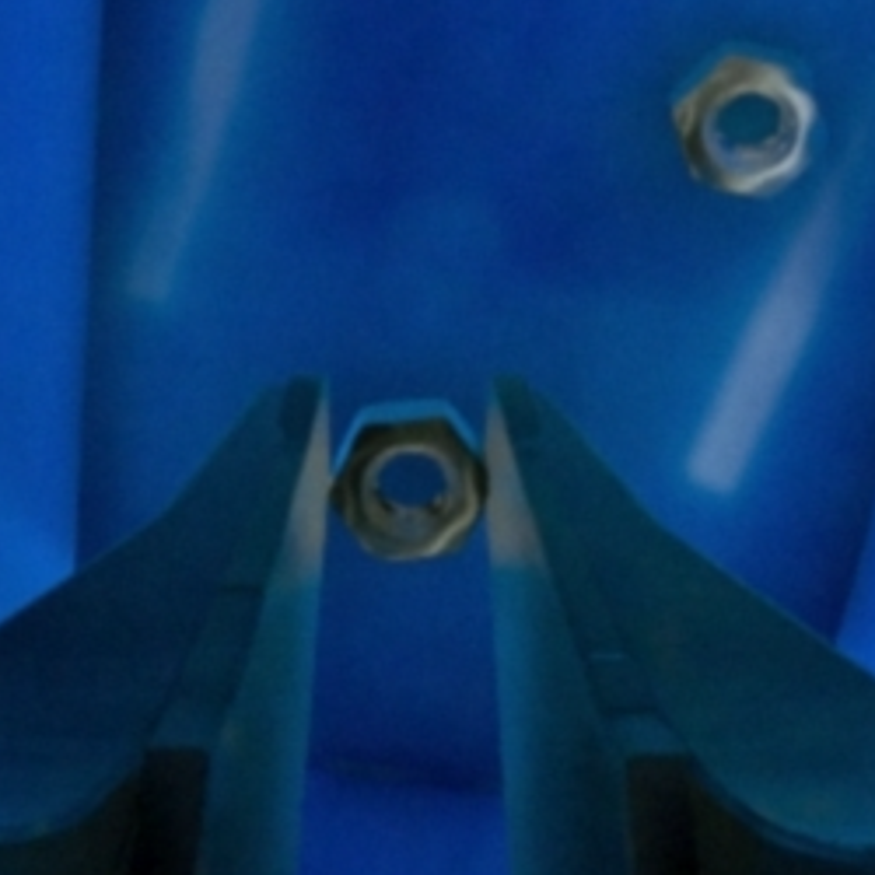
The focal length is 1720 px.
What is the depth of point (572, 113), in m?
0.157
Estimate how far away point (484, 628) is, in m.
0.180
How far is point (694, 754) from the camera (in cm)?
7.1
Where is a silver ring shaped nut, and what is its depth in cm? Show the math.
Location: (705, 148)
Endpoints: (724, 38), (771, 195)
Size in pixels = sqrt((771 - 724)**2 + (195 - 38)**2) = 164 px
Physical size ~ 1.5 cm
Distance from the camera = focal length * physical size / size in pixels = 1720 * 1.5 / 164 = 15.7 cm
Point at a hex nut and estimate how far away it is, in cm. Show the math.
Location: (386, 516)
Endpoints: (409, 399), (409, 559)
Size in pixels = 559 - 399 = 160 px
Physical size ~ 1.4 cm
Distance from the camera = focal length * physical size / size in pixels = 1720 * 1.4 / 160 = 15.1 cm
